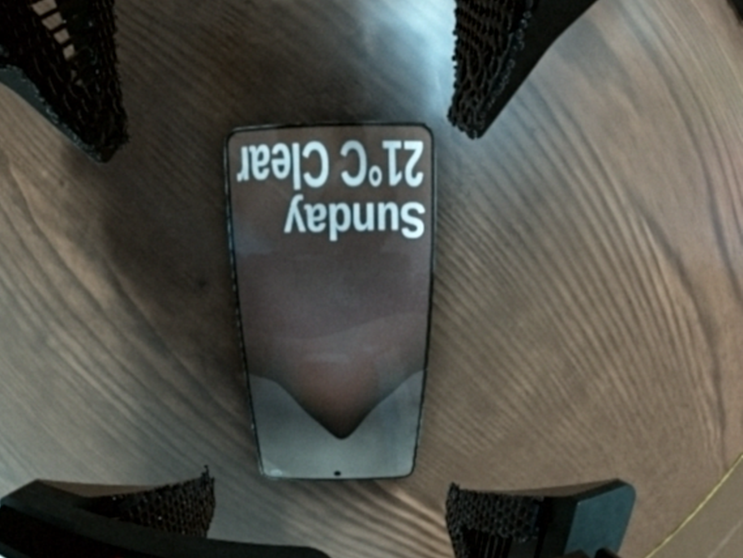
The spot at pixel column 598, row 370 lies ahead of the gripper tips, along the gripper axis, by 3.1 cm.
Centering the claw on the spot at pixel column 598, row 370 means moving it 14.6 cm to the right and 3.7 cm up.
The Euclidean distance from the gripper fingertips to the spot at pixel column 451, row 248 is 11.0 cm.
